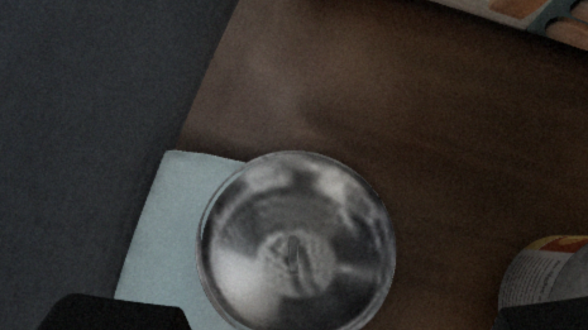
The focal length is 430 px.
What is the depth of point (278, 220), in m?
0.190
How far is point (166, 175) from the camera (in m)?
0.190
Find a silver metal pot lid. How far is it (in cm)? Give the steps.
Location: (330, 229)
Endpoints: (202, 215), (391, 279)
Size in the image = √((391 − 202)² + (279 − 215)²) = 200 px
Real size ≈ 9.4 cm
Distance = focal length × real size ÷ size in the image = 430 × 9.4 ÷ 200 = 20.2 cm
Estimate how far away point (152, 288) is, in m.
0.183
